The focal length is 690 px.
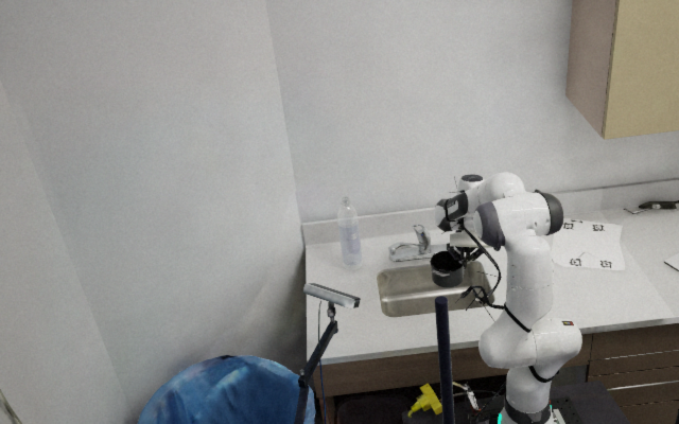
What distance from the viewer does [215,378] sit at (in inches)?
88.30

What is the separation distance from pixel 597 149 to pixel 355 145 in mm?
891

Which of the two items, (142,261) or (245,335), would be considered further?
(245,335)

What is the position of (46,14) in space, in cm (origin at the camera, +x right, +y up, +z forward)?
(-71.3, 48.1, 167.5)

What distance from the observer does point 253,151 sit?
2.324 metres

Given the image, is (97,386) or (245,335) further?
(245,335)

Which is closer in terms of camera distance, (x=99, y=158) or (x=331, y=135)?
(x=99, y=158)

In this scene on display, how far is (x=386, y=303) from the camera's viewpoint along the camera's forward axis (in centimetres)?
255.5

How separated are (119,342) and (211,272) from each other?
0.380 m

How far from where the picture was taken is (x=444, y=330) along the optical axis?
57.14 inches

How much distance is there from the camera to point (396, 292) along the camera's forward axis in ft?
8.411

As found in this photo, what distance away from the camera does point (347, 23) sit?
222.6 centimetres

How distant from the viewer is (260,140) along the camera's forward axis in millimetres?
2335

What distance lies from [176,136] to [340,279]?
31.06 inches

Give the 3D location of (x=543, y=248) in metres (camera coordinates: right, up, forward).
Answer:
(0.474, -0.085, 1.598)

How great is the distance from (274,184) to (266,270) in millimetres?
334

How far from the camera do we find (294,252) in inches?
104.10
